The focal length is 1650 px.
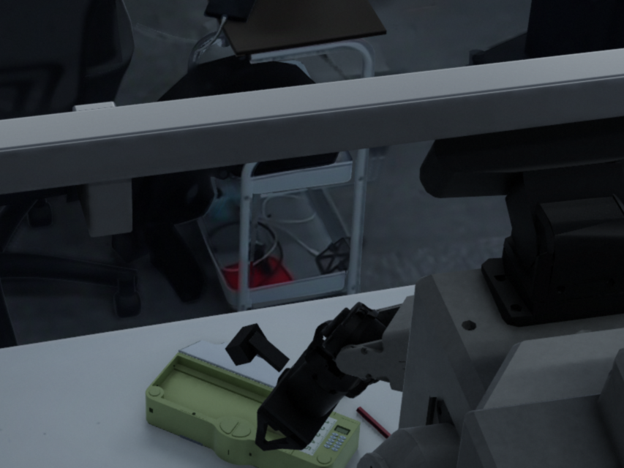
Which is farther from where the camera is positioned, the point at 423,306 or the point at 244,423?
the point at 244,423

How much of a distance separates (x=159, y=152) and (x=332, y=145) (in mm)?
100

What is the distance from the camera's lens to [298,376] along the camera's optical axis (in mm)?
1805

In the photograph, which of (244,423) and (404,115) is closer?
(404,115)

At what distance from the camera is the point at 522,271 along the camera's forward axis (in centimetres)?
109.0

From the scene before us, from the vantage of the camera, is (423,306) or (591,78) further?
(423,306)

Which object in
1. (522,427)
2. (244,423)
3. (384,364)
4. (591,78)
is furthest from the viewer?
(244,423)

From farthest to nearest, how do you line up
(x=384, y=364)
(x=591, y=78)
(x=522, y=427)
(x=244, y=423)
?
(x=244, y=423), (x=384, y=364), (x=591, y=78), (x=522, y=427)

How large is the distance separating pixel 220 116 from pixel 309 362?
895mm

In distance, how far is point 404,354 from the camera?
1.69 m

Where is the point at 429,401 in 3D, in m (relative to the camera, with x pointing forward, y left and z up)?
(1.128, -0.080, -0.114)

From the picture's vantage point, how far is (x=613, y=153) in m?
1.09

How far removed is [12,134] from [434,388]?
366mm

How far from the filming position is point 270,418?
182.8cm

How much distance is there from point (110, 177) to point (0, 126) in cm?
6.5

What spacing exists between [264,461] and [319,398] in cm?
20.5

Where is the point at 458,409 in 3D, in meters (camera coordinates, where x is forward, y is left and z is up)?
(1.063, -0.094, -0.113)

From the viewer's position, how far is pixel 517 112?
0.96 meters

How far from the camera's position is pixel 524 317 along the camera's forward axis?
3.551ft

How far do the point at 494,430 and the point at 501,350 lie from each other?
0.592ft

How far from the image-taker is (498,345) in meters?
1.07

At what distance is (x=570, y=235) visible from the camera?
1.05 m

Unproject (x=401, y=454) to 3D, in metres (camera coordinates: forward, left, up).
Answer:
(1.066, -0.058, -0.142)
